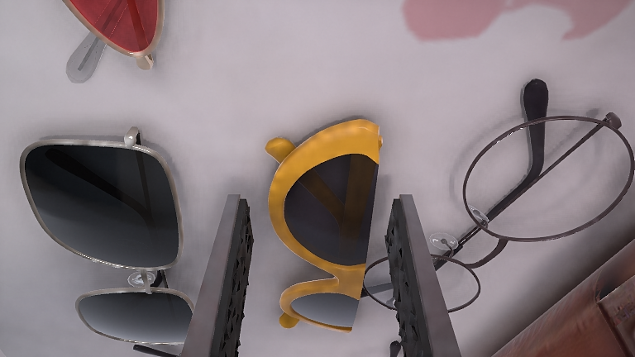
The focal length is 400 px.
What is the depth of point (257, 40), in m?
0.113
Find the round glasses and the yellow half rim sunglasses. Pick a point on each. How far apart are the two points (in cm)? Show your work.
Round glasses: at (539, 156), depth: about 12.9 cm
Yellow half rim sunglasses: at (318, 225), depth: about 14.8 cm
Difference in the image plane: about 7.5 cm
Depth difference = 14.8 - 12.9 = 1.9 cm
Straight-line distance = sqrt(difference in the image plane^2 + depth difference^2) = sqrt(7.5^2 + 1.9^2) = 7.7 cm
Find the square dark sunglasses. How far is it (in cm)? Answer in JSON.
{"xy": [74, 192], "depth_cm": 13.8}
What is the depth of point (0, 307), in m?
0.218
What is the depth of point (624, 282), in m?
0.155
